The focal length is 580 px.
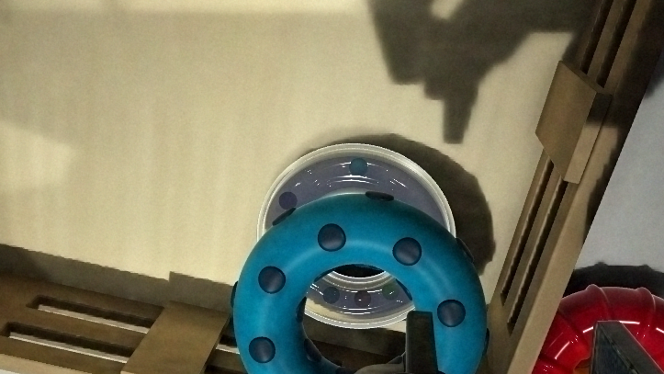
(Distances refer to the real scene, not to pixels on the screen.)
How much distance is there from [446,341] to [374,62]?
109mm

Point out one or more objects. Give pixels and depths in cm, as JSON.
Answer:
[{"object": "blue ring", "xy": [260, 308], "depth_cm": 21.6}]

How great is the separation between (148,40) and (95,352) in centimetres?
13.7

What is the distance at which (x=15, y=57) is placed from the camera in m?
0.249

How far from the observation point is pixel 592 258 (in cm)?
25.1

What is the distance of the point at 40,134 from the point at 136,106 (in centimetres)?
4.7

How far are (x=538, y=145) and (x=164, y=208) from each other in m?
0.165

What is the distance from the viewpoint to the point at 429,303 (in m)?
0.208

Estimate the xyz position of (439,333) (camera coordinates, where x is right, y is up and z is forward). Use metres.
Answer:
(0.039, -0.053, 0.208)

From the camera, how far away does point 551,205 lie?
0.208m

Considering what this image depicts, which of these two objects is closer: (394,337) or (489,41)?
(489,41)

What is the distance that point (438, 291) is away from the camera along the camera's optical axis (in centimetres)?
20.5

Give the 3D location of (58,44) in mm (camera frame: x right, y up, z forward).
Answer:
(-111, 58, 244)

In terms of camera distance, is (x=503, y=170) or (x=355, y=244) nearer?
(x=355, y=244)

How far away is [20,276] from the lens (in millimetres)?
293

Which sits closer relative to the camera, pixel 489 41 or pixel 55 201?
pixel 489 41

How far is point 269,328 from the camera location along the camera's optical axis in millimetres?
217

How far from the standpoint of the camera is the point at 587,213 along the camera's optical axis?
0.614 feet
